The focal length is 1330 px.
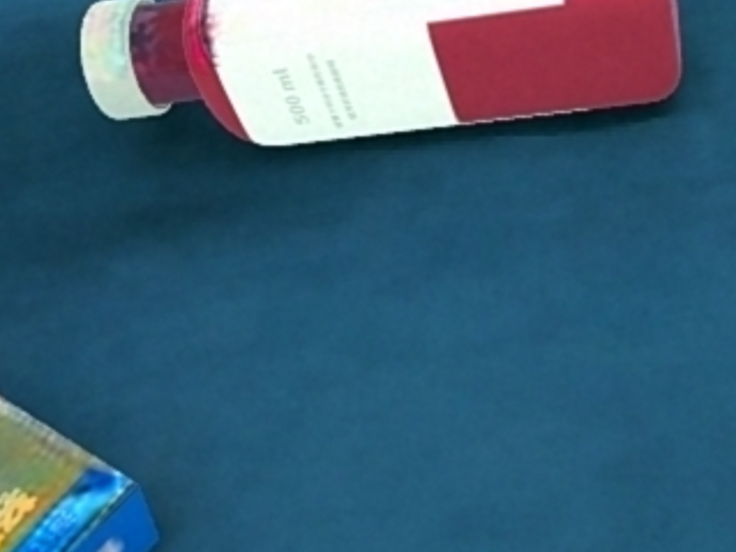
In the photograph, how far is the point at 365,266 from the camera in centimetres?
38.6

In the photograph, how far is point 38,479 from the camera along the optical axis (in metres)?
0.333

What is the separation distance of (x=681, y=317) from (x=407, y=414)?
7.5cm

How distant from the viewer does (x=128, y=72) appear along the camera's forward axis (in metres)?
0.426

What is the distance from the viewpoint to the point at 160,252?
412 millimetres

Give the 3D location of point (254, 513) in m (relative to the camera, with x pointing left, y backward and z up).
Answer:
(0.028, -0.334, -0.058)

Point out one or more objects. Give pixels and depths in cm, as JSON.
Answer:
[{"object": "bottle", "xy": [481, 8], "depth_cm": 37.7}]

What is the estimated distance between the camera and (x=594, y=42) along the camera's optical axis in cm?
37.9

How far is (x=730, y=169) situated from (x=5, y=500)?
214 millimetres

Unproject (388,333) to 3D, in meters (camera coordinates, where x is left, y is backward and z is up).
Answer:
(-0.006, -0.365, -0.016)

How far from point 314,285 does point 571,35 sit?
10.3 centimetres

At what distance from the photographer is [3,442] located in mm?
344

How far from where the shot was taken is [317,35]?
15.41 inches

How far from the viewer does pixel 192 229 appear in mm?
416
